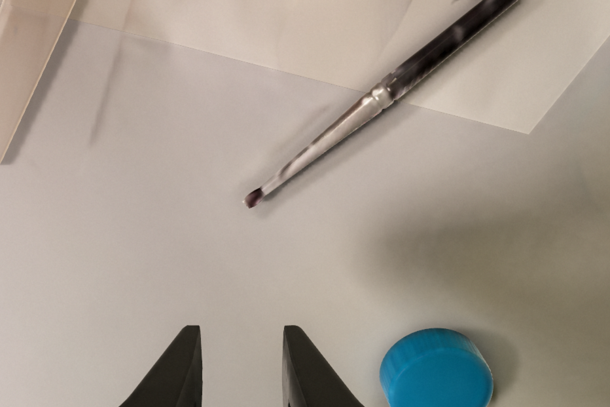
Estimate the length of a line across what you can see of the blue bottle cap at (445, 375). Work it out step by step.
Real span ≈ 2.9 cm
Endpoints: (388, 404), (482, 357)
Span in the image = √((482 − 388)² + (404 − 357)²) = 105 px
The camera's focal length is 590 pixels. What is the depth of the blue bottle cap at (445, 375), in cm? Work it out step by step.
Distance = focal length × real span ÷ span in the image = 590 × 2.9 ÷ 105 = 16.3 cm
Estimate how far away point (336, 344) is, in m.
0.176
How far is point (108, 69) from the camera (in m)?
0.145
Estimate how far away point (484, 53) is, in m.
0.142
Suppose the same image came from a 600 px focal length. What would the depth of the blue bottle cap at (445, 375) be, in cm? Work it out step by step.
Distance = focal length × real span ÷ span in the image = 600 × 2.9 ÷ 105 = 16.6 cm
